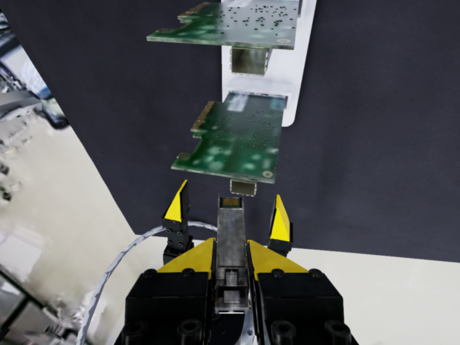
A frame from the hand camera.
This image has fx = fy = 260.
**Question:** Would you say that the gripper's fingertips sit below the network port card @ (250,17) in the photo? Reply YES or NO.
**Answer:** YES.

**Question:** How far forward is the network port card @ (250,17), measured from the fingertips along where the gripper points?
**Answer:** 44 mm.

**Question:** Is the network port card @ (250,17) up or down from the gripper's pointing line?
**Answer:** Up.

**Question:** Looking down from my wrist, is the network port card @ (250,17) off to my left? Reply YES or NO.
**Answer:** NO.

